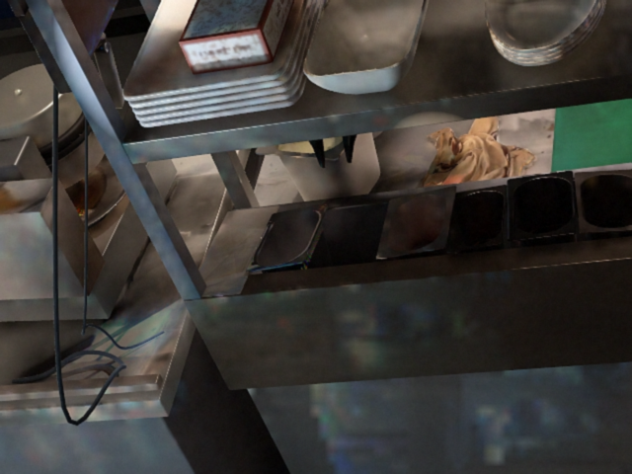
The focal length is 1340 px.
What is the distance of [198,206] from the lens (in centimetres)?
235.6

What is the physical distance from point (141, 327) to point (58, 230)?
22.3 cm

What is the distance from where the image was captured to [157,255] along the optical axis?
2.292 meters

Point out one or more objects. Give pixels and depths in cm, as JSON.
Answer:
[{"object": "food pan", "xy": [299, 226], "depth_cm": 216.0}]

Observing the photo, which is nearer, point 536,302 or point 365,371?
point 536,302

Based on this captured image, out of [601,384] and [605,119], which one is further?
[605,119]

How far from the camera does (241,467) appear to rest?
7.679ft

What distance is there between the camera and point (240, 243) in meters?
2.131

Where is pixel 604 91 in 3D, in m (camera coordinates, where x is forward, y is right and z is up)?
(1.629, 0.350, 0.177)

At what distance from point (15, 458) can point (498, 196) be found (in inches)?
35.53

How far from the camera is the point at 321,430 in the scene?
7.291ft

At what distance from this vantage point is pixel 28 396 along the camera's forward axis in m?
2.115

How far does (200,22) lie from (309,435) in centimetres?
78.6

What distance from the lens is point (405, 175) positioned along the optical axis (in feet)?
7.368

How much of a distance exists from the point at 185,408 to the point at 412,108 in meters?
0.711

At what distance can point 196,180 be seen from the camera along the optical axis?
2416 millimetres

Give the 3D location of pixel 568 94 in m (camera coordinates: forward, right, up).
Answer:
(1.642, 0.308, 0.174)
